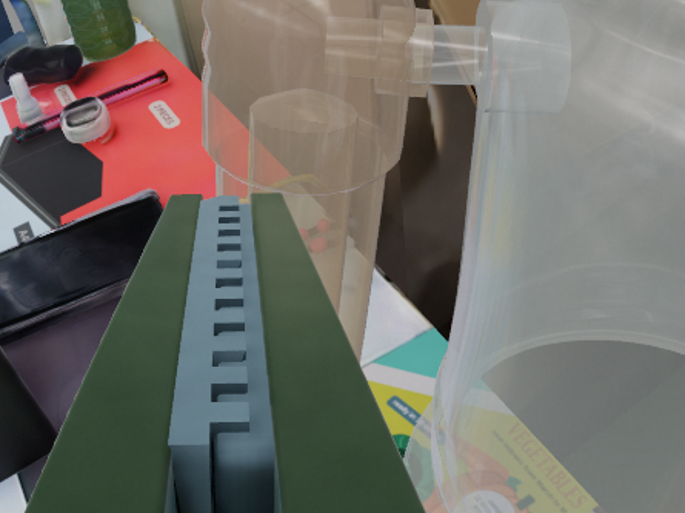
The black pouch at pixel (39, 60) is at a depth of 61.6 cm.
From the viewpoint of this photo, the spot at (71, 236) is 46.4 cm away.
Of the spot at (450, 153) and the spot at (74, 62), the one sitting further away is the spot at (74, 62).
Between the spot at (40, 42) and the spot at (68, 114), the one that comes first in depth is the spot at (68, 114).
